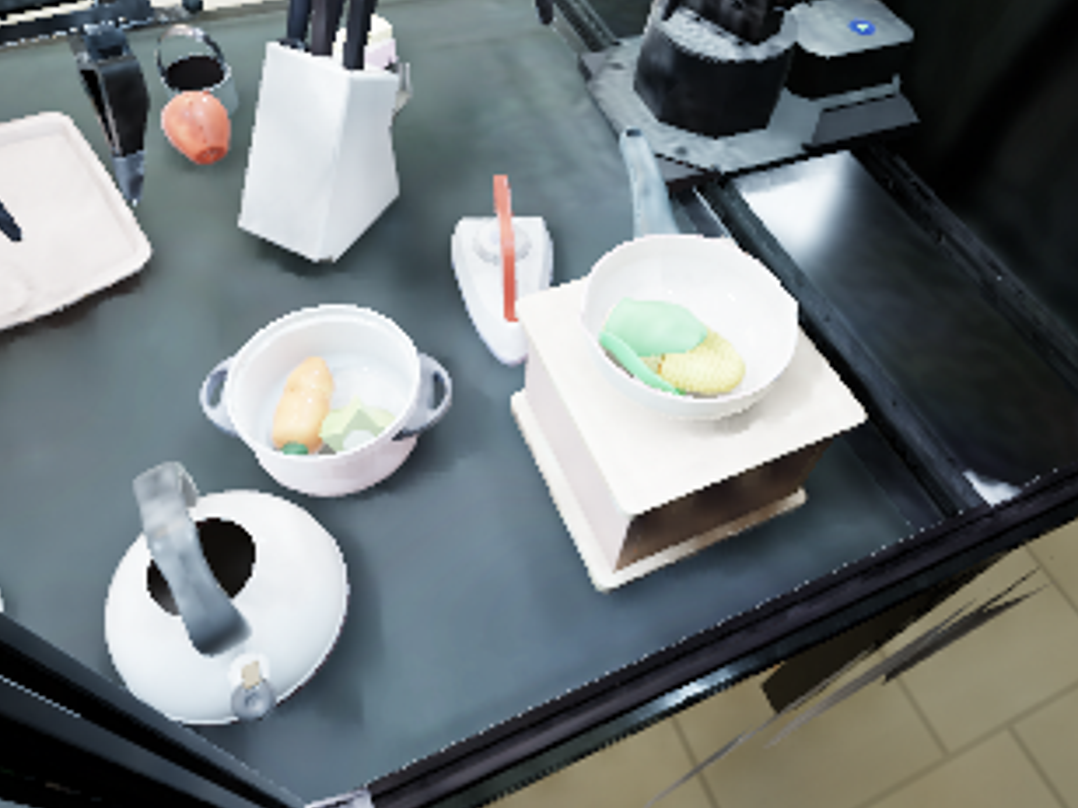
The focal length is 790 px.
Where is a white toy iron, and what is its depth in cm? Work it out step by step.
Position in the image: (491, 257)
Endpoints: (502, 175), (502, 359)
Size in pixels = 359 − 175 = 184 px
Physical size ≈ 13.3 cm
Depth = focal length × physical size / size in pixels = 790 × 13.3 / 184 = 57.1 cm
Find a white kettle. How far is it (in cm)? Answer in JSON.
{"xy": [183, 603], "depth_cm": 34.2}
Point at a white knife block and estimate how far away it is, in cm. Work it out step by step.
Position in the image: (306, 180)
Endpoints: (252, 144), (395, 167)
Size in pixels = √((395 − 252)² + (167 − 144)²) = 145 px
Physical size ≈ 10.5 cm
Depth = focal length × physical size / size in pixels = 790 × 10.5 / 145 = 57.2 cm
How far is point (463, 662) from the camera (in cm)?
44.2
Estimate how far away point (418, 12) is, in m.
0.82
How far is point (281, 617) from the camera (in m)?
0.40
